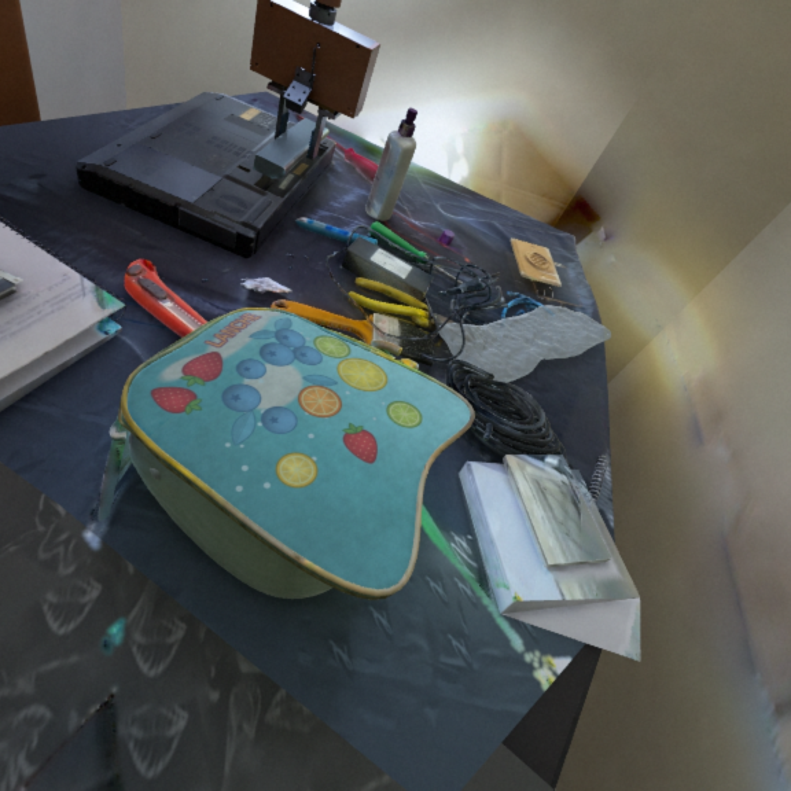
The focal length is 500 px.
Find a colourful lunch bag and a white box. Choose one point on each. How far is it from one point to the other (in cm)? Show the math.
Colourful lunch bag: pixel (271, 482), depth ≈ 31.3 cm
White box: pixel (603, 593), depth ≈ 48.8 cm
Offset across the image ≈ 32.0 cm
Depth offset = 48.8 − 31.3 = 17.5 cm
Total distance = √(offset across the image² + depth offset²) = √(32.0² + 17.5²) = 36.5 cm
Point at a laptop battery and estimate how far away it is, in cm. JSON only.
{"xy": [268, 161], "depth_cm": 68.5}
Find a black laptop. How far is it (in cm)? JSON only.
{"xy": [223, 217], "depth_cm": 65.0}
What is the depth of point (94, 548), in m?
0.39
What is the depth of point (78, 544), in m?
0.39
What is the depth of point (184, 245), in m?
0.65
